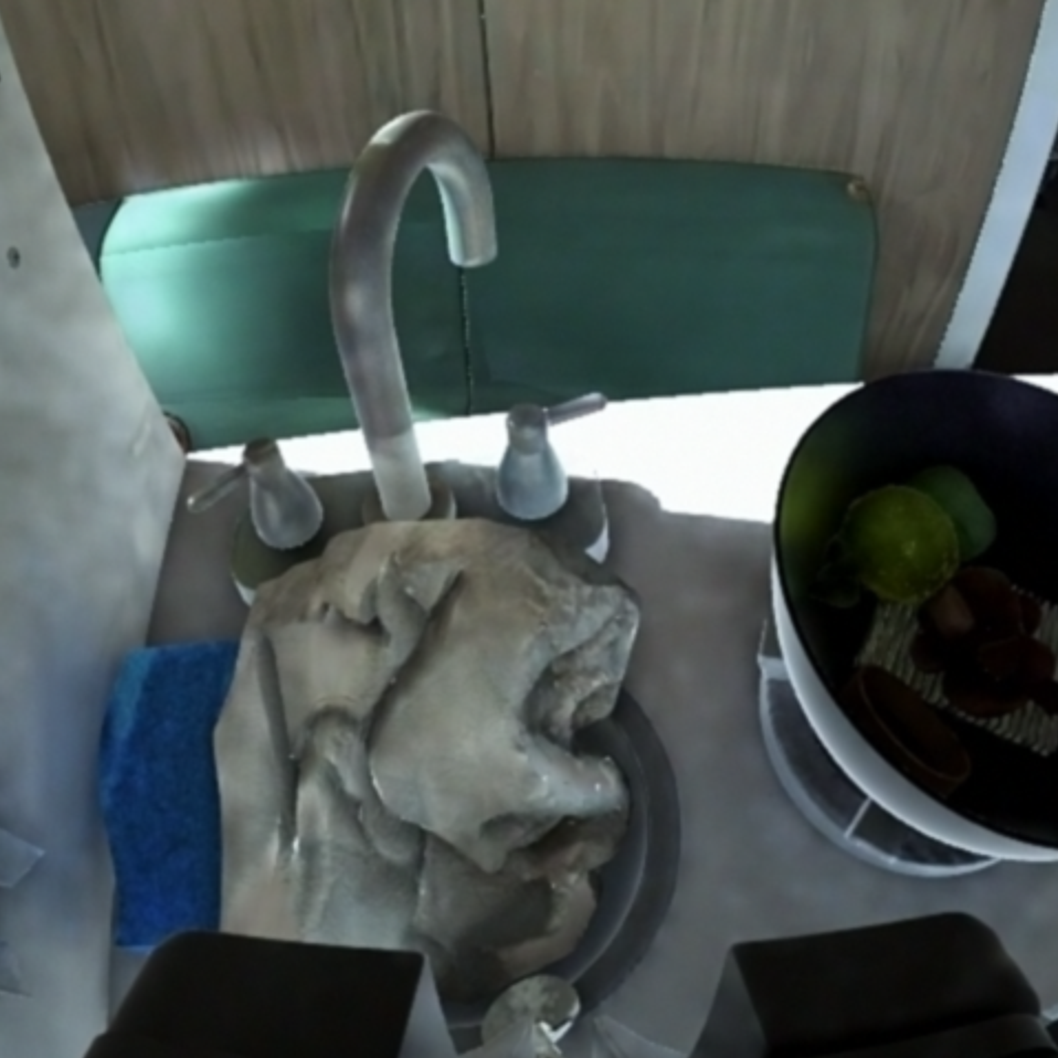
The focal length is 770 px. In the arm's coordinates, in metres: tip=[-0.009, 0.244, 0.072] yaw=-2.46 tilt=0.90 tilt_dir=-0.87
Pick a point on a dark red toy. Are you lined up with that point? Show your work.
Dark red toy: pixel (970, 648)
Going straight down, the gripper lands at: (567, 1033)
Error right in the picture ~ 0.126 m
Error up in the picture ~ 0.097 m
Picture right, in the arm's axes = (cos(yaw), sin(yaw)) = (cos(-2.46), sin(-2.46)) = (-0.777, -0.630)
Picture up, in the arm's axes = (-sin(yaw), cos(yaw)) = (0.630, -0.777)
Move = error right * picture right + error up * picture up = 0.126 * (-0.777, -0.630) + 0.097 * (0.630, -0.777) = (-0.037, -0.155) m
New position = tip + move = (-0.009, 0.244) + (-0.037, -0.155) = (-0.046, 0.089) m
Length of the move = sqrt((-0.037)**2 + (-0.155)**2) = 0.159 m
Lined up (within 0.02 m)? 0.159 >= 0.02, so no
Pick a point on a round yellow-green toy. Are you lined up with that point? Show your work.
Round yellow-green toy: pixel (886, 551)
Going straight down, the gripper lands at: (567, 1033)
Error right in the picture ~ 0.106 m
Error up in the picture ~ 0.134 m
Picture right, in the arm's axes = (cos(yaw), sin(yaw)) = (cos(-2.46), sin(-2.46)) = (-0.777, -0.630)
Picture up, in the arm's axes = (-sin(yaw), cos(yaw)) = (0.630, -0.777)
Move = error right * picture right + error up * picture up = 0.106 * (-0.777, -0.630) + 0.134 * (0.630, -0.777) = (0.002, -0.171) m
New position = tip + move = (-0.009, 0.244) + (0.002, -0.171) = (-0.007, 0.073) m
Length of the move = sqrt(0.002**2 + (-0.171)**2) = 0.171 m
Lined up (within 0.02 m)? 0.171 >= 0.02, so no
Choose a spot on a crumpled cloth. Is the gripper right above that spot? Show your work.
Crumpled cloth: pixel (414, 699)
Going straight down, the gripper lands at: (567, 1033)
Error right in the picture ~ -0.044 m
Error up in the picture ~ 0.099 m
Picture right, in the arm's axes = (cos(yaw), sin(yaw)) = (cos(-2.46), sin(-2.46)) = (-0.777, -0.630)
Picture up, in the arm's axes = (-sin(yaw), cos(yaw)) = (0.630, -0.777)
Move = error right * picture right + error up * picture up = -0.044 * (-0.777, -0.630) + 0.099 * (0.630, -0.777) = (0.097, -0.049) m
New position = tip + move = (-0.009, 0.244) + (0.097, -0.049) = (0.088, 0.195) m
Length of the move = sqrt(0.097**2 + (-0.049)**2) = 0.109 m
Lined up (within 0.02 m)? 0.109 >= 0.02, so no
